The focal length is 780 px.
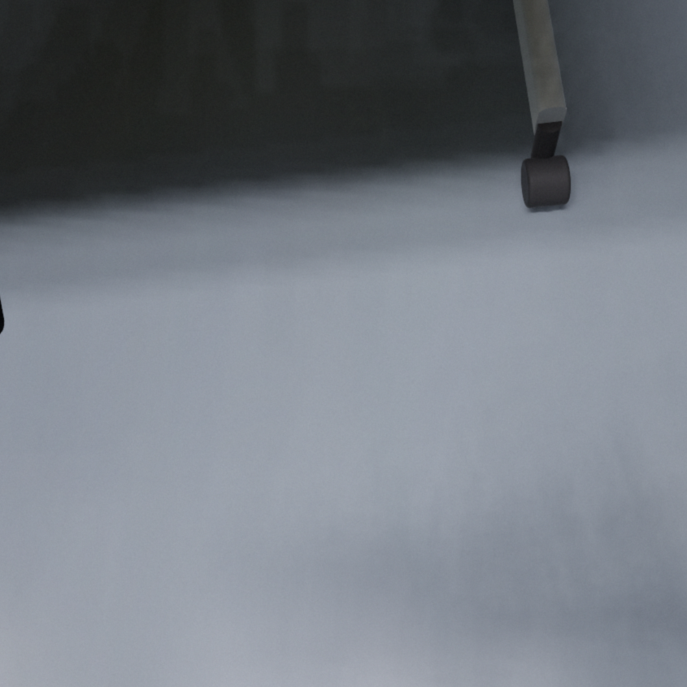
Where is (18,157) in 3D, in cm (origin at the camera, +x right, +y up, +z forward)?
(-35.6, 20.4, 85.6)

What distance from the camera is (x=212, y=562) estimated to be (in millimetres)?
688

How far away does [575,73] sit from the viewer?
2.668 feet

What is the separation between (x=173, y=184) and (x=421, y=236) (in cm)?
27.0

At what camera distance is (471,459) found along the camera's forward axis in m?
0.692

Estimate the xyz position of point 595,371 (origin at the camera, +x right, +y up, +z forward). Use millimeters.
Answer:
(230, -26, 705)

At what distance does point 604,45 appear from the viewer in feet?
2.693

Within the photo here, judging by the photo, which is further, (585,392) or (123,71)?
(123,71)

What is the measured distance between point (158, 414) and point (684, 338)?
492 millimetres

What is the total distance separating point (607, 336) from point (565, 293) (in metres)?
0.057

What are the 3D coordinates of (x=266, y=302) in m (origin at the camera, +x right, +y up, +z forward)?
(-0.076, 0.041, 0.765)

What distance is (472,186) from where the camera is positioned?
78.2 centimetres

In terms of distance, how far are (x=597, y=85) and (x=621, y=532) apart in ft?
1.497

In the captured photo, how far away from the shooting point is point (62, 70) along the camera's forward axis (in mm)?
890

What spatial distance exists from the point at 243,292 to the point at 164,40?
1.104 ft

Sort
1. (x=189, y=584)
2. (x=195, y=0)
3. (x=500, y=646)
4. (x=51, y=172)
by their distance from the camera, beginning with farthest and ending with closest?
(x=195, y=0) > (x=51, y=172) > (x=189, y=584) > (x=500, y=646)

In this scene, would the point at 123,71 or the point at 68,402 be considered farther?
the point at 123,71

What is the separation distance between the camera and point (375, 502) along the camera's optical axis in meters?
0.689

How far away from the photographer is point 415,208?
781 mm

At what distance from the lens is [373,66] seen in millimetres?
845

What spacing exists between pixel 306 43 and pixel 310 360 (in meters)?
0.374

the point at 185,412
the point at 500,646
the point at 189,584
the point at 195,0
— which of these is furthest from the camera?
the point at 195,0

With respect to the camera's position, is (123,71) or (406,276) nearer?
(406,276)
